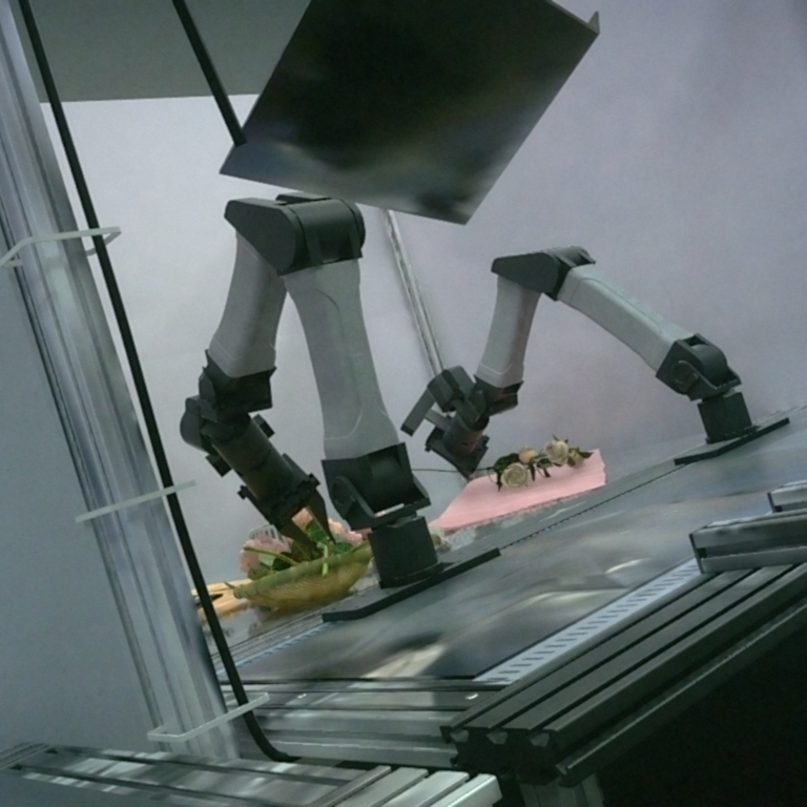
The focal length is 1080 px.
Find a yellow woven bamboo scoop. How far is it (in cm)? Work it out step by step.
Location: (272, 590)
Endpoints: (248, 599), (367, 565)
Span in pixels = √((367 − 248)² + (599 − 565)²) = 124 px
Physical span ≈ 14.2 cm
Distance from the camera = focal length × physical span ÷ span in pixels = 1080 × 14.2 ÷ 124 = 123.7 cm
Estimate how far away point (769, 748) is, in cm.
239.2
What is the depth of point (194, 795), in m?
0.631
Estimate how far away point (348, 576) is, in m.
1.217
